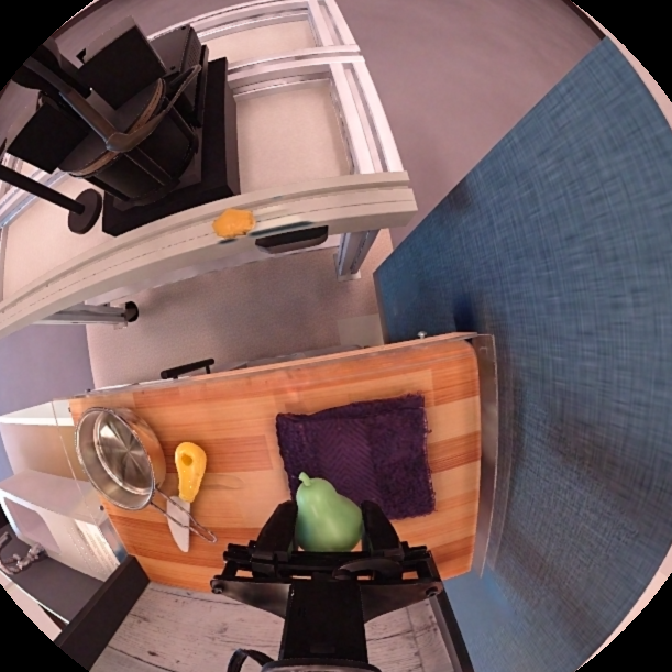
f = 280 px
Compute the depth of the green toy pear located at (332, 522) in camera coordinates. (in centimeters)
The green toy pear located at (332, 522) sits about 12.1 centimeters away.
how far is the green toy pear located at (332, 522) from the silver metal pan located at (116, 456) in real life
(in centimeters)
They're about 22.2 centimeters apart.
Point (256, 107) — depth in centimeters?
Somewhere near 24.3 centimeters.
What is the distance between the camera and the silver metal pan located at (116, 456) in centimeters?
19.6 centimeters, roughly.
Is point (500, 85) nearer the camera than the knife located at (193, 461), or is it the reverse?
The knife located at (193, 461), by the look of it.
